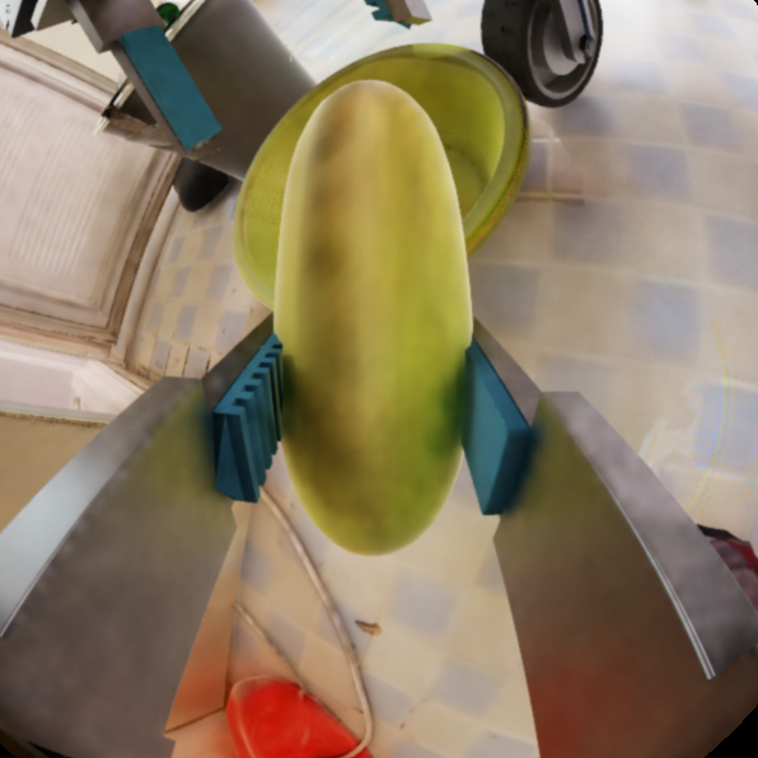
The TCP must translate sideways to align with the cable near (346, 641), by 2 cm left.
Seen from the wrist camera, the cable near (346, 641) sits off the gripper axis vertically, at 38 cm down.
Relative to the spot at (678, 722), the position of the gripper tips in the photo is higher.
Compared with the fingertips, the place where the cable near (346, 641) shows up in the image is lower.
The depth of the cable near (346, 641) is 31 cm.
